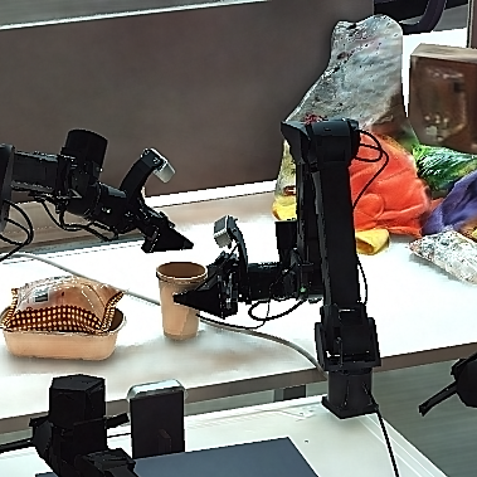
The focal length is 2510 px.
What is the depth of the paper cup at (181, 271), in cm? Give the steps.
Physical span ≈ 7.6 cm
Opposite edges: (156, 271), (207, 271)
Span in the image = 207 - 156 = 51 px
Depth = focal length × physical span / span in the image = 2510 × 7.6 / 51 = 374.0 cm
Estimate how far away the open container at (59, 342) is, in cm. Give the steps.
Physical span ≈ 16.4 cm
Opposite edges: (10, 351), (118, 332)
Span in the image = √((118 - 10)² + (351 - 332)²) = 110 px
Depth = focal length × physical span / span in the image = 2510 × 16.4 / 110 = 374.2 cm
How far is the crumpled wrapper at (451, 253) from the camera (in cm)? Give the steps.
Physical span ≈ 6.4 cm
Opposite edges: (443, 269), (462, 235)
Span in the image = √((462 - 443)² + (269 - 235)²) = 39 px
Depth = focal length × physical span / span in the image = 2510 × 6.4 / 39 = 411.9 cm
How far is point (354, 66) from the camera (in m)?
4.19
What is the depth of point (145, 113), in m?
4.17
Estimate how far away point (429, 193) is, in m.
4.10
